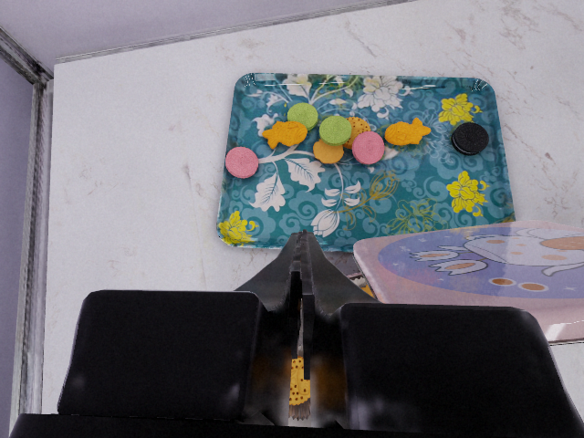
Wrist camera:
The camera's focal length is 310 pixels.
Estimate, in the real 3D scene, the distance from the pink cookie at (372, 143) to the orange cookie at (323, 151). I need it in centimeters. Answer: approximately 7 cm
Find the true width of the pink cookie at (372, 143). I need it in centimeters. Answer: approximately 5 cm
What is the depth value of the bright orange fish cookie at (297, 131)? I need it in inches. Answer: approximately 17 in
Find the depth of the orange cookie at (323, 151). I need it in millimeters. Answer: approximately 426 mm
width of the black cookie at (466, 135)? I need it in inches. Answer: approximately 2 in
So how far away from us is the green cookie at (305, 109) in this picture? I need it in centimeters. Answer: approximately 45 cm
